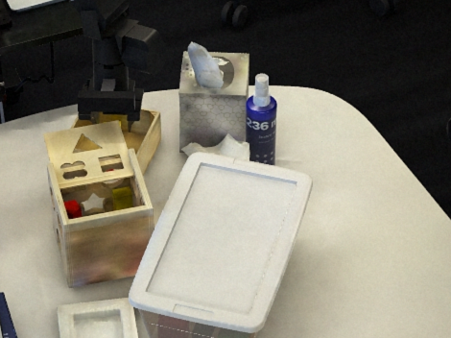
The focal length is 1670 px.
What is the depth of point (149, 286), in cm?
243.9
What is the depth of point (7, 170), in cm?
280.0
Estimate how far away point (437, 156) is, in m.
3.92
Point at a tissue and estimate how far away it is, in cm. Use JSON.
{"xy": [204, 70], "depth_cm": 272.4}
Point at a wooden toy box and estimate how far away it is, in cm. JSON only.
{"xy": [87, 257], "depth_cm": 256.2}
